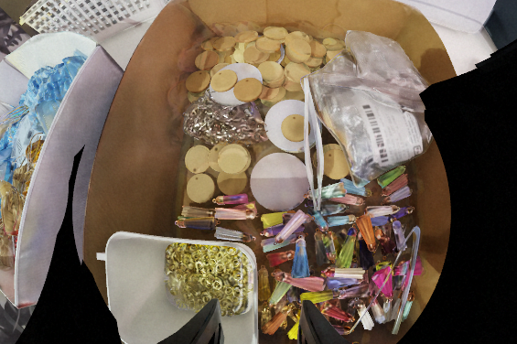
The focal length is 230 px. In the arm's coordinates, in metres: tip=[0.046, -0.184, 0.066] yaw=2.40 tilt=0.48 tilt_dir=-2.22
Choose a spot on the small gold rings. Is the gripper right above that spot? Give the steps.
Small gold rings: at (173, 284)
Going straight down, the gripper lands at: (266, 275)
Error right in the picture ≈ -0.078 m
Error up in the picture ≈ -0.014 m
Picture right, in the arm's axes = (cos(yaw), sin(yaw)) = (cos(2.40), sin(2.40)) = (-0.737, 0.675)
Picture up, in the arm's axes = (-sin(yaw), cos(yaw)) = (-0.675, -0.737)
Move = error right × picture right + error up × picture up = -0.078 × (-0.737, 0.675) + (-0.014) × (-0.675, -0.737) = (0.067, -0.042) m
New position = tip + move = (0.046, -0.184) + (0.067, -0.042) = (0.113, -0.226) m
Length of the move = √(0.067² + (-0.042)²) = 0.079 m
Lined up (within 0.02 m)? 0.079 ≥ 0.02, so no
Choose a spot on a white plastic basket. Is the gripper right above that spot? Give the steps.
White plastic basket: at (138, 14)
Going straight down, the gripper lands at: (266, 275)
Error right in the picture ≈ -0.195 m
Error up in the picture ≈ 0.328 m
Picture right, in the arm's axes = (cos(yaw), sin(yaw)) = (cos(2.40), sin(2.40)) = (-0.737, 0.675)
Picture up, in the arm's axes = (-sin(yaw), cos(yaw)) = (-0.675, -0.737)
Move = error right × picture right + error up × picture up = -0.195 × (-0.737, 0.675) + 0.328 × (-0.675, -0.737) = (-0.078, -0.373) m
New position = tip + move = (0.046, -0.184) + (-0.078, -0.373) = (-0.032, -0.557) m
Length of the move = √((-0.078)² + (-0.373)²) = 0.381 m
Lined up (within 0.02 m)? 0.381 ≥ 0.02, so no
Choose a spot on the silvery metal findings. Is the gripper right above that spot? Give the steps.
Silvery metal findings: at (239, 121)
Going straight down, the gripper lands at: (266, 275)
Error right in the picture ≈ -0.023 m
Error up in the picture ≈ 0.131 m
Picture right, in the arm's axes = (cos(yaw), sin(yaw)) = (cos(2.40), sin(2.40)) = (-0.737, 0.675)
Picture up, in the arm's axes = (-sin(yaw), cos(yaw)) = (-0.675, -0.737)
Move = error right × picture right + error up × picture up = -0.023 × (-0.737, 0.675) + 0.131 × (-0.675, -0.737) = (-0.071, -0.112) m
New position = tip + move = (0.046, -0.184) + (-0.071, -0.112) = (-0.025, -0.296) m
Length of the move = √((-0.071)² + (-0.112)²) = 0.133 m
Lined up (within 0.02 m)? 0.133 ≥ 0.02, so no
